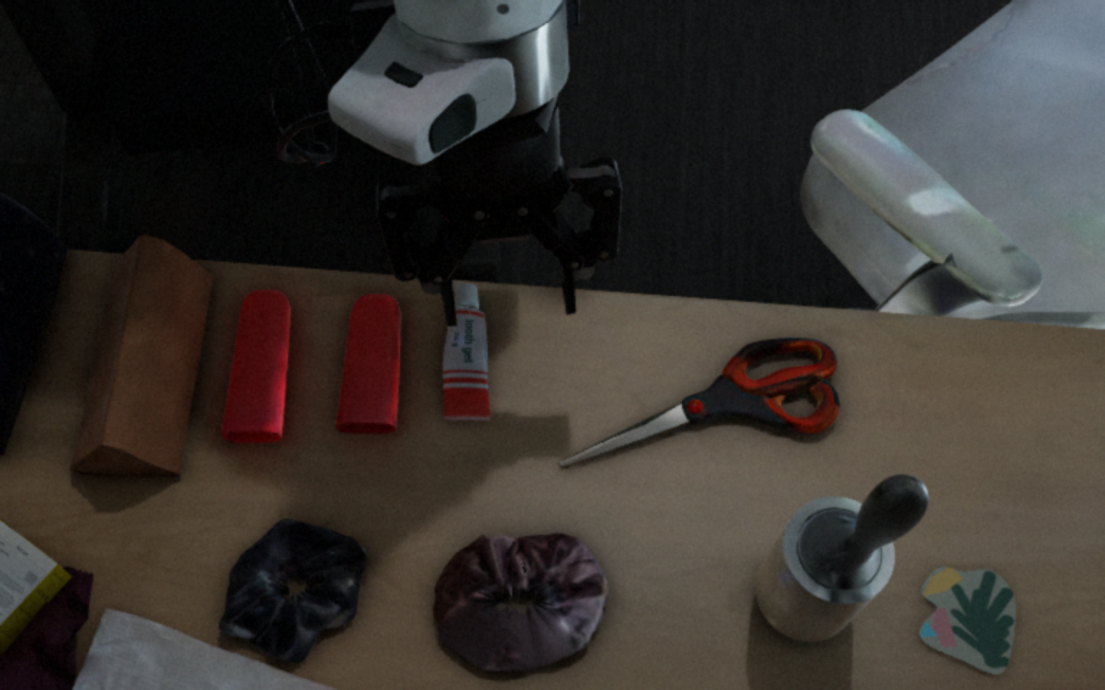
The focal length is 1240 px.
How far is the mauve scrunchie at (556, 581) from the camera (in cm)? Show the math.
True size ~ 11.4 cm
Opposite edges: (433, 604), (606, 600)
Size in the image = sqrt((606 - 433)**2 + (604 - 600)**2) = 173 px
Distance = focal length * true size / size in the image = 1240 * 11.4 / 173 = 81.7 cm
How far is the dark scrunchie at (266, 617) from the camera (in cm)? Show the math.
True size ~ 9.2 cm
Opposite edges: (275, 658), (310, 524)
Size in the image = sqrt((310 - 275)**2 + (658 - 524)**2) = 138 px
Distance = focal length * true size / size in the image = 1240 * 9.2 / 138 = 82.7 cm
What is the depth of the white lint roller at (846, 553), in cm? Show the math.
True size ~ 6.6 cm
Opposite edges: (791, 517), (887, 581)
Size in the image = sqrt((887 - 791)**2 + (581 - 517)**2) = 115 px
Distance = focal length * true size / size in the image = 1240 * 6.6 / 115 = 71.2 cm
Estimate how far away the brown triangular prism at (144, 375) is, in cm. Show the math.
True size ~ 16.6 cm
Opposite edges: (124, 477), (172, 245)
Size in the image = sqrt((172 - 124)**2 + (477 - 245)**2) = 237 px
Distance = focal length * true size / size in the image = 1240 * 16.6 / 237 = 86.9 cm
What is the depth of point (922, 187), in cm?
107.7
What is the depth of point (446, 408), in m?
0.884
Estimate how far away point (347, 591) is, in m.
0.811
